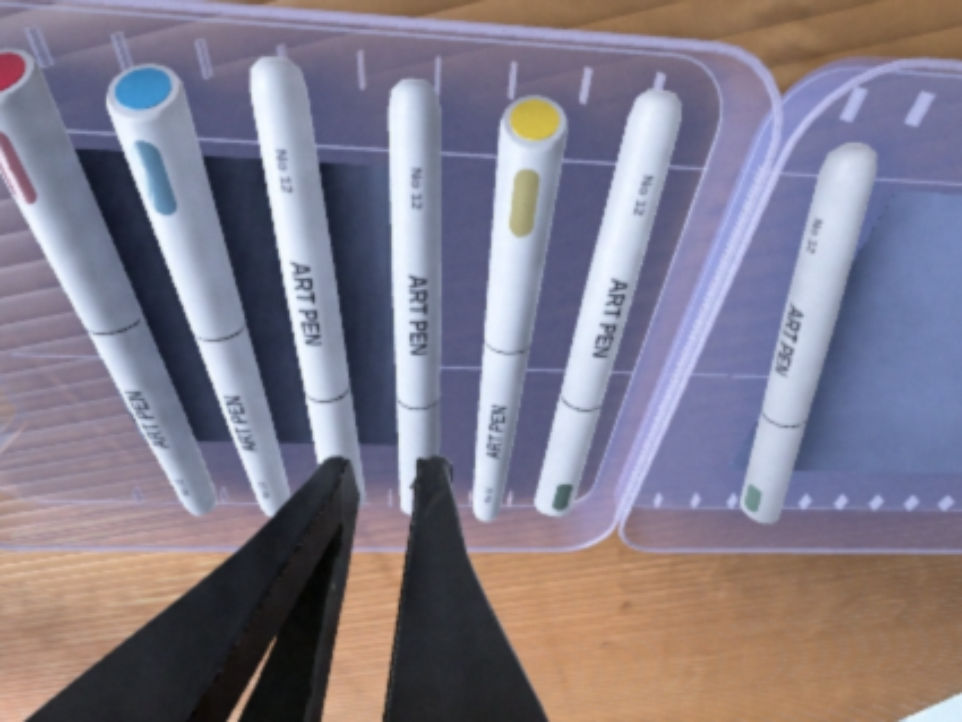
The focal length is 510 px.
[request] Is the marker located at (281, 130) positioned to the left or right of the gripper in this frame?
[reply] Left
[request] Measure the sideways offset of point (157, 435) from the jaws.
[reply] Left: 7.0 cm
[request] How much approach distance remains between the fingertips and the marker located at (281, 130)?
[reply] Around 2.3 cm
